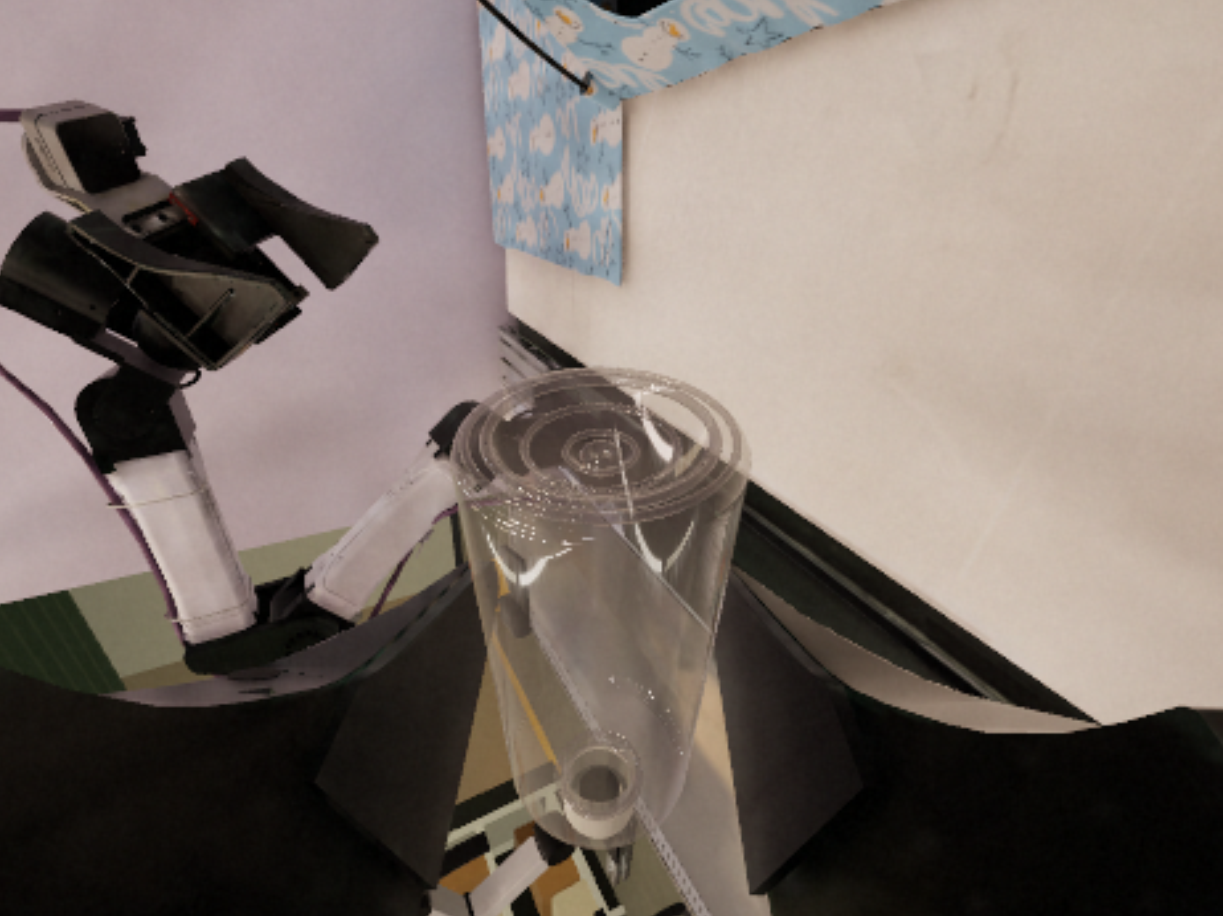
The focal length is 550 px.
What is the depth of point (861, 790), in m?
0.063
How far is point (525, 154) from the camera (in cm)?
62.6
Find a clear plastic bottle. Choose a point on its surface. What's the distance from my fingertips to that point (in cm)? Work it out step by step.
Where the fingertips would meet: pixel (603, 553), depth ≈ 13.7 cm
Clear plastic bottle: pixel (549, 504), depth ≈ 8.7 cm
Ahead = object depth - fingertip depth = 8.7 - 13.7 = -5.0 cm
Right of the fingertips ≈ -0.9 cm
Down from the fingertips ≈ -1.4 cm
Total distance = √(ahead² + right² + down²) = √((-5.0)² + (-0.9)² + (-1.4)²) = 5.3 cm
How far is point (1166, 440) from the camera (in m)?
0.206
